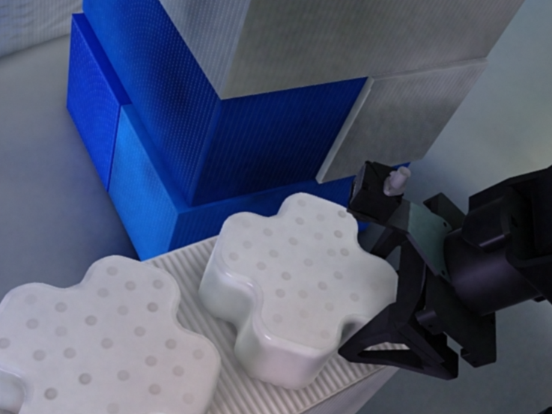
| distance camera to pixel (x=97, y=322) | 15 inches |
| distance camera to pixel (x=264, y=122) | 23 inches |
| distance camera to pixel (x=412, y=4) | 22 inches |
